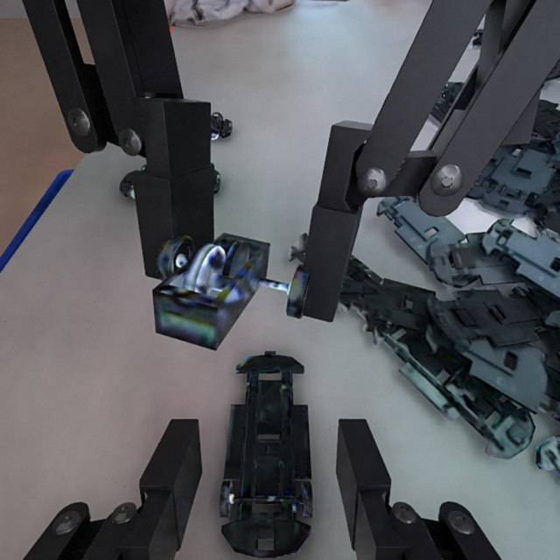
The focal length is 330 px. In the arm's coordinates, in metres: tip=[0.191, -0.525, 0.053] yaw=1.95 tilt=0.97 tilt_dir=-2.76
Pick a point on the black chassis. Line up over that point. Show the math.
Black chassis: pixel (246, 421)
Where the gripper would land: (270, 477)
Gap right in the image ≈ -0.009 m
Gap up in the image ≈ 0.018 m
Image right, in the arm's axes = (cos(yaw), sin(yaw)) = (cos(1.95), sin(1.95)) = (-0.370, 0.929)
Image up, in the arm's axes = (-sin(yaw), cos(yaw)) = (-0.929, -0.370)
Move = gap right × image right + gap up × image up = -0.009 × (-0.370, 0.929) + 0.018 × (-0.929, -0.370) = (-0.013, -0.015) m
Target = tip + move = (0.191, -0.525) + (-0.013, -0.015) = (0.178, -0.540) m
Distance to move = √((-0.013)² + (-0.015)²) = 0.01985 m
Lined up before the move (within 0.02 m)? 0.01985 < 0.02, so yes
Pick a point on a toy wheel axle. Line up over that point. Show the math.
Toy wheel axle: pixel (227, 503)
Where the gripper would land: (270, 477)
Gap right in the image ≈ -0.013 m
Gap up in the image ≈ -0.008 m
Image right, in the arm's axes = (cos(yaw), sin(yaw)) = (cos(1.95), sin(1.95)) = (-0.370, 0.929)
Image up, in the arm's axes = (-sin(yaw), cos(yaw)) = (-0.929, -0.370)
Move = gap right × image right + gap up × image up = -0.013 × (-0.370, 0.929) + (-0.008) × (-0.929, -0.370) = (0.012, -0.009) m
Target = tip + move = (0.191, -0.525) + (0.012, -0.009) = (0.203, -0.534) m
Distance to move = √(0.012² + (-0.009)²) = 0.015 m
Lined up before the move (within 0.02 m)? 0.015 < 0.02, so yes
